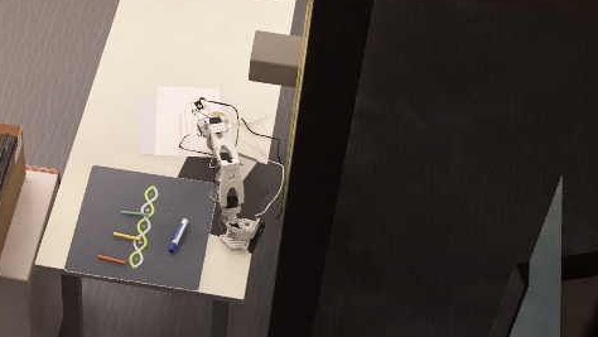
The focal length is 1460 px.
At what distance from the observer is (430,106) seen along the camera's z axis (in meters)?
5.63

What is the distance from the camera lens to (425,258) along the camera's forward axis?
517.7cm

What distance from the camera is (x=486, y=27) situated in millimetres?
5929

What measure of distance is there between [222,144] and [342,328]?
1.07 meters

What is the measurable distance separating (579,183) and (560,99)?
1.370 ft

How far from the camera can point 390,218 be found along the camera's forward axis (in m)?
5.27

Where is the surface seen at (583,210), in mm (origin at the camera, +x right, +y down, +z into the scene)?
(1040, 152, 5380)

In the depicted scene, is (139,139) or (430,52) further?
(430,52)

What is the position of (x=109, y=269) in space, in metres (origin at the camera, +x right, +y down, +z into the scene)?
(-0.537, 0.285, 4.127)

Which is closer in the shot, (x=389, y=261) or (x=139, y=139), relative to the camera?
(x=139, y=139)

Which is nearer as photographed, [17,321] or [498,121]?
[17,321]

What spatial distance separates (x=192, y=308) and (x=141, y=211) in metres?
0.78

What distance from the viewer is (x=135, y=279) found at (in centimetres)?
411.3

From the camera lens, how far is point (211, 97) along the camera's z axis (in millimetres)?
4567

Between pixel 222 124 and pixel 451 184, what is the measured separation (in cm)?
145.9

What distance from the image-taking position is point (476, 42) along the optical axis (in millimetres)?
5870

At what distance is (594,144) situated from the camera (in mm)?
5586
